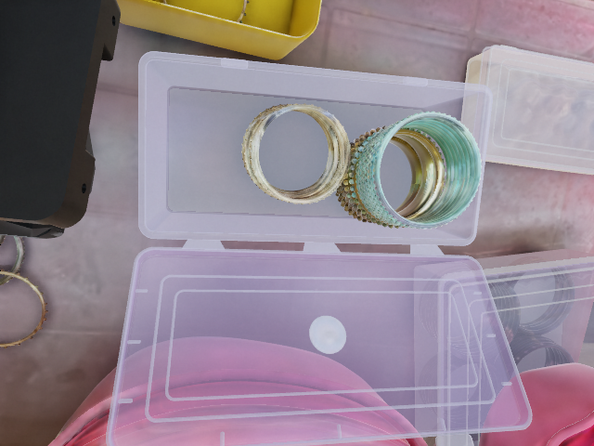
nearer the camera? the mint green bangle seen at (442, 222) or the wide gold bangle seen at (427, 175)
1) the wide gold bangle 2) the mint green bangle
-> 2) the mint green bangle
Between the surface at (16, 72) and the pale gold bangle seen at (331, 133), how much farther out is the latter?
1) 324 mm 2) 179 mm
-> 2) 179 mm
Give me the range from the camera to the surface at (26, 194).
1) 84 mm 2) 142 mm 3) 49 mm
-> 1) 84 mm
